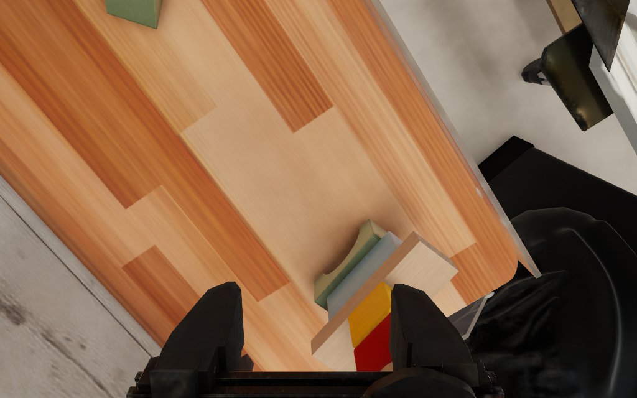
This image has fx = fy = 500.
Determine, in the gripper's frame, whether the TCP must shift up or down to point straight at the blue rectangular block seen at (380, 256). Down
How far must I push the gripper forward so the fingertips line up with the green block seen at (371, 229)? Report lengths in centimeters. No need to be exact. Roughly 14 centimeters
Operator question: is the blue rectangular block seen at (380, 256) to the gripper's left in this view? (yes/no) No
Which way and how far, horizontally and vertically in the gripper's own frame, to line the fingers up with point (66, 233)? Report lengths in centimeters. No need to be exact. Left by 17 centimeters, then down by 3 centimeters
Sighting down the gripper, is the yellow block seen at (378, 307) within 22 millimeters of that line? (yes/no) No
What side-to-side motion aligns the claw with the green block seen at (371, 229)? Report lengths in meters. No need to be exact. Right by 0.03 meters
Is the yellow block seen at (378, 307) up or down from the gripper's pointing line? Down
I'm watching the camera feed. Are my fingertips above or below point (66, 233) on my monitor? Below
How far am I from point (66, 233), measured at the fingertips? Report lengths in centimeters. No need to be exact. Roughly 23 centimeters
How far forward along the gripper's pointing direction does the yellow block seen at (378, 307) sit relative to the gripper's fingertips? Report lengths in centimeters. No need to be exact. Roughly 6 centimeters
